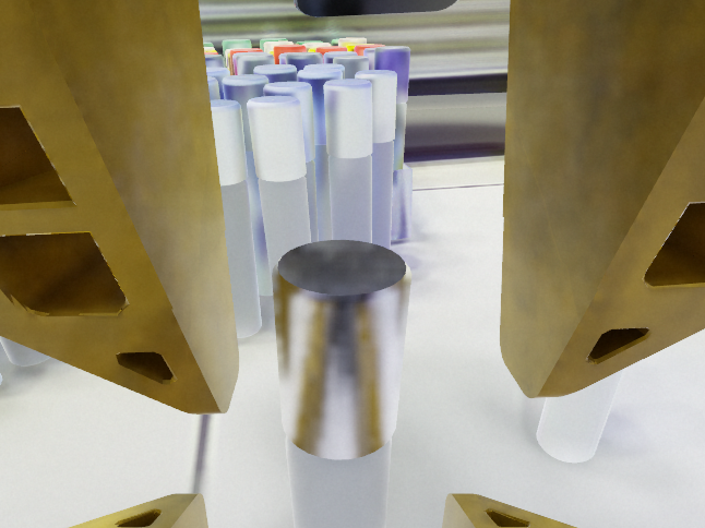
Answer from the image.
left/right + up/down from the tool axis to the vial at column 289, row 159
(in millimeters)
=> The planar move that aligns the end effector with the vial at column 289, row 159 is 12 mm left and 53 mm up.
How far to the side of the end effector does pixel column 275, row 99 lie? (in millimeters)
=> The left/right displacement of pixel column 275, row 99 relative to the tool tip is 16 mm left.
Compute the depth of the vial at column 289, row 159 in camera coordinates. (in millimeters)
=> The camera is separated from the vial at column 289, row 159 by 151 mm.
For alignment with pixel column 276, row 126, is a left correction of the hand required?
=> yes
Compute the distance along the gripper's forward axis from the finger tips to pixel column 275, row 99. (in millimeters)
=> In the gripper's forward direction, the gap from the tips to pixel column 275, row 99 measures 96 mm.
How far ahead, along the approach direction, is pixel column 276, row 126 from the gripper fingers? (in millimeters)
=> Along the gripper's pointing direction, pixel column 276, row 126 lies ahead of the fingertips by 89 mm.
